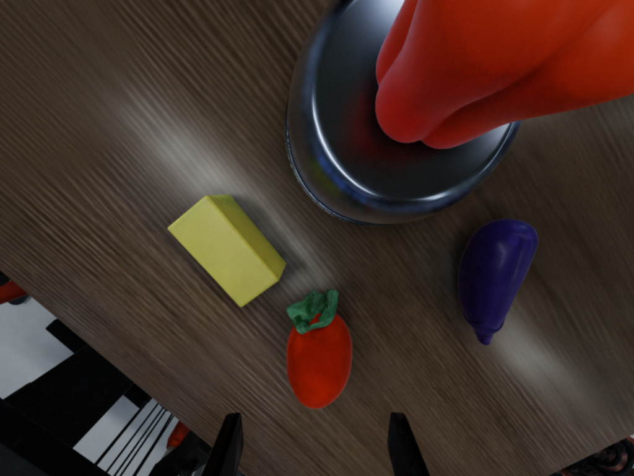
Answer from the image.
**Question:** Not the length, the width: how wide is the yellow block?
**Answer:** 3.9 cm

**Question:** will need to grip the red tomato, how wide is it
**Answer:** 4.0 cm

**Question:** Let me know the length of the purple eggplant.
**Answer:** 7.3 cm

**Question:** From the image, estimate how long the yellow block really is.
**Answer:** 5.9 cm

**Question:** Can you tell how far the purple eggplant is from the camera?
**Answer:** 12.6 cm

